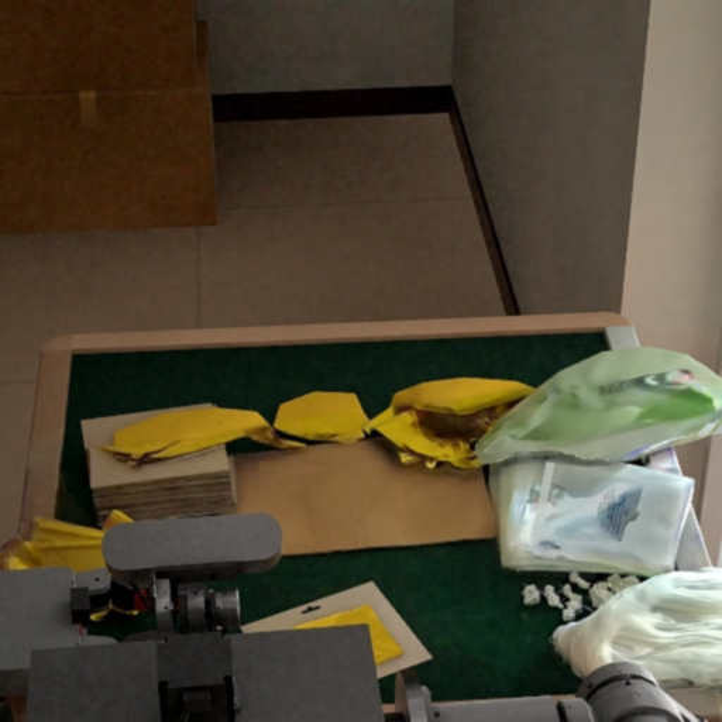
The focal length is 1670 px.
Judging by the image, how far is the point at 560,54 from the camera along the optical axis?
3333mm

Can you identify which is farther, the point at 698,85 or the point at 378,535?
the point at 698,85

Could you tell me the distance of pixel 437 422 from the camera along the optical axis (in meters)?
2.45

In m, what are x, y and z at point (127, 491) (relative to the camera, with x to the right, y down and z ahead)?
(-0.326, 0.182, 2.341)

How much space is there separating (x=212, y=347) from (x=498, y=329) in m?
0.47

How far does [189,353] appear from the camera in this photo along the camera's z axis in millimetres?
2709

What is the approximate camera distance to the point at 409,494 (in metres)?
2.40

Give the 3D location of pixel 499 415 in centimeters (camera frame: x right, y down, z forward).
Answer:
(20.6, 8.0, 248.0)

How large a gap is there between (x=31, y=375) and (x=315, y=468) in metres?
1.65

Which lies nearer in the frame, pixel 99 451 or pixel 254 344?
pixel 99 451

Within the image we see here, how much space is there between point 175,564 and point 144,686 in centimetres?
15.6

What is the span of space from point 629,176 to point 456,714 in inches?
56.42

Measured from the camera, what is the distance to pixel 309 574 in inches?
88.96

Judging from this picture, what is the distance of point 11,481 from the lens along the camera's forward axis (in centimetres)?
360.0

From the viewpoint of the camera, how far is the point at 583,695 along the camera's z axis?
1.63m

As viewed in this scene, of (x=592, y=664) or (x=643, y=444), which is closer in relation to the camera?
(x=592, y=664)

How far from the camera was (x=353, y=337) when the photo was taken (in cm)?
273.0
